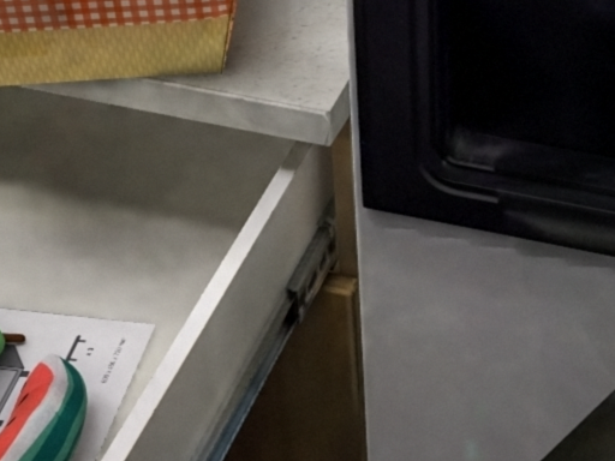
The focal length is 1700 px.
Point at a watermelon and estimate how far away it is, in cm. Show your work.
Pixel: (47, 411)
Endpoints: (11, 415), (72, 457)
Size in the image = sqrt((72 - 11)^2 + (457 - 415)^2) = 74 px
Physical size ≈ 4.8 cm
Depth = focal length * physical size / size in the image = 1700 * 4.8 / 74 = 110.3 cm
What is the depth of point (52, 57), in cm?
116.3
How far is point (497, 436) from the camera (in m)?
1.051
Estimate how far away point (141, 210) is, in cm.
131.7
